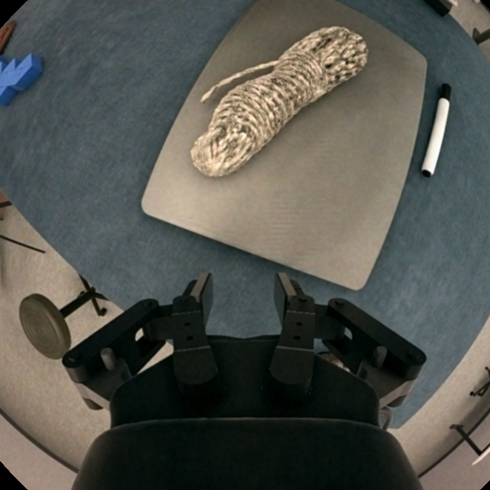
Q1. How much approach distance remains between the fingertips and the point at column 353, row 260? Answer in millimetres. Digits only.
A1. 40

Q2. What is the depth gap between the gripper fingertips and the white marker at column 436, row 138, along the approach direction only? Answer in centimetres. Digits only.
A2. 5.5

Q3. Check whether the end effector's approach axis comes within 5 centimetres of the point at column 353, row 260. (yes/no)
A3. no

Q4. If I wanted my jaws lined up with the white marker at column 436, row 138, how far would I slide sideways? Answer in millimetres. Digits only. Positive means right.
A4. +212

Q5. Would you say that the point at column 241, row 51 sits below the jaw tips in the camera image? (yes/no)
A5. no

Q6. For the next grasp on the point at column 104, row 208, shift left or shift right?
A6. left

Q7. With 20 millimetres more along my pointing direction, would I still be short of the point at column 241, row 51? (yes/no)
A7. yes

